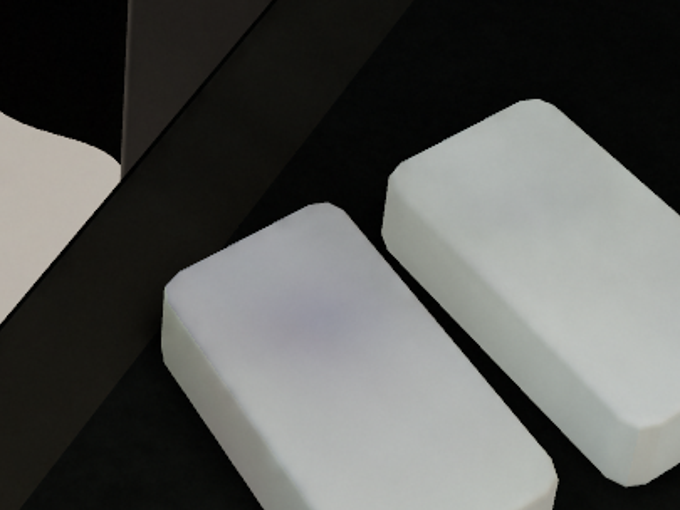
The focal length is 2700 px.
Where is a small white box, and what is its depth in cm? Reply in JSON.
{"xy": [264, 346], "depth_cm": 34.7}
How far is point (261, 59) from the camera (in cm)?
41.2
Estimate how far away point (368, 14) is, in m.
0.421
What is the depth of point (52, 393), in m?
0.358
